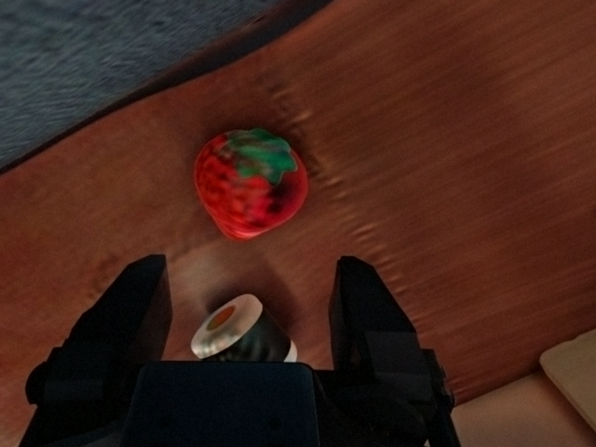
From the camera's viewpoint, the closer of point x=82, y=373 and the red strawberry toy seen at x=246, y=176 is point x=82, y=373.
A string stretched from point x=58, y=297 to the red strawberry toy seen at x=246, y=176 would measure 5 in.
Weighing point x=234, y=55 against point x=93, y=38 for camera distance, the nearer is point x=93, y=38.
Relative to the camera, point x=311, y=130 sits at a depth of 8 in.
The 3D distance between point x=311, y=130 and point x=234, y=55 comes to 3 in.
